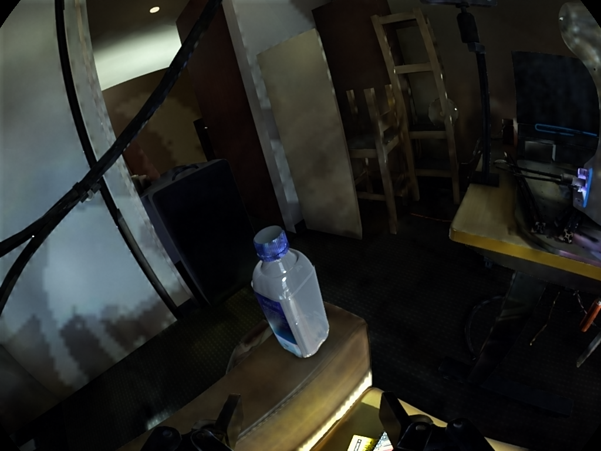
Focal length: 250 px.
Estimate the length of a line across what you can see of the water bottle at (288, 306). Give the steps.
True size ≈ 7.1 cm
Opposite edges: (265, 316), (320, 293)
Size in the image = sqrt((320 - 265)^2 + (316 - 293)^2) = 60 px
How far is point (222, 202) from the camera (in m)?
1.24
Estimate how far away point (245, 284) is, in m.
1.44
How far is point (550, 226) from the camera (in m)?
0.29
